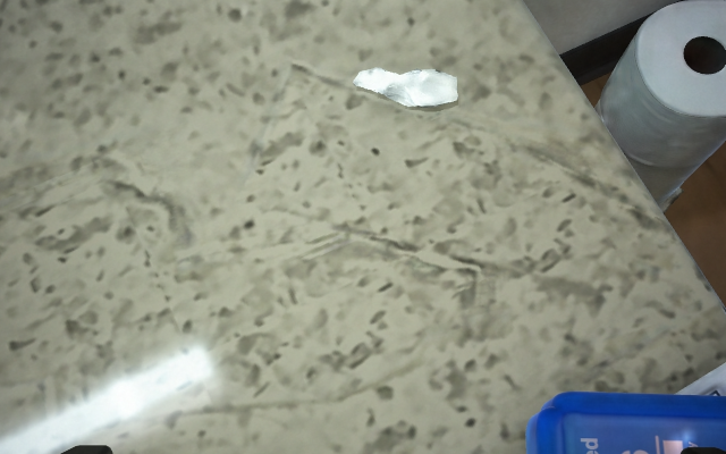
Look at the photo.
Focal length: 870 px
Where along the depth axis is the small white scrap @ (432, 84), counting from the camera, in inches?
approx. 8.6 in

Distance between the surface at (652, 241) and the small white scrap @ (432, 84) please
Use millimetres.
approx. 65 mm

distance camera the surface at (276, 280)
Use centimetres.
approx. 20.1 cm

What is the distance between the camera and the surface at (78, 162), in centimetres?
approx. 21.0 cm

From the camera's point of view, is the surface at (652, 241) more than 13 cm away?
yes

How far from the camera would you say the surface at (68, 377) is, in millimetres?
approx. 192 mm

